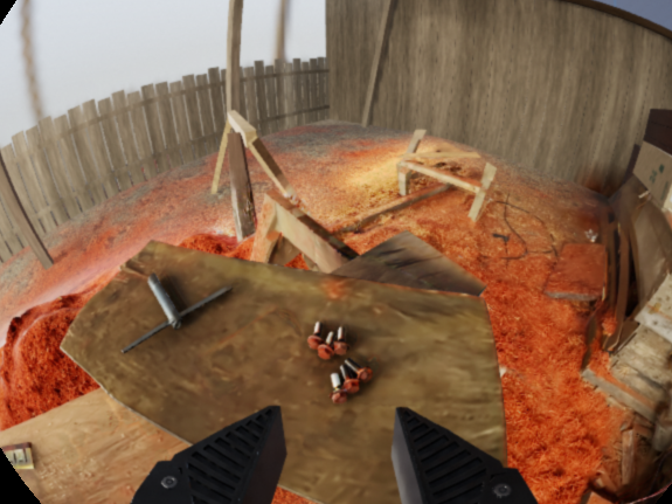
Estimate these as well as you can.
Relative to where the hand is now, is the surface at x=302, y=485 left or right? left
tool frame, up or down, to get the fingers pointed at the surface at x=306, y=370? down
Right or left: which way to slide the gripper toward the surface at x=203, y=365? left
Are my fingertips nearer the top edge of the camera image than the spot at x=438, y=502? yes
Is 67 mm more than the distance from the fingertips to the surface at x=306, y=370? no
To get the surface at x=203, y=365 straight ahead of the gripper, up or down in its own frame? down
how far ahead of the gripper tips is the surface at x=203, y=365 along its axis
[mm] 81
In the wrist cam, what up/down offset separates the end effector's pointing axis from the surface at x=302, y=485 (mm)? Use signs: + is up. -66
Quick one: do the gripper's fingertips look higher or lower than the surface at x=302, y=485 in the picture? higher
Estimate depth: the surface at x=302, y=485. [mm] 114
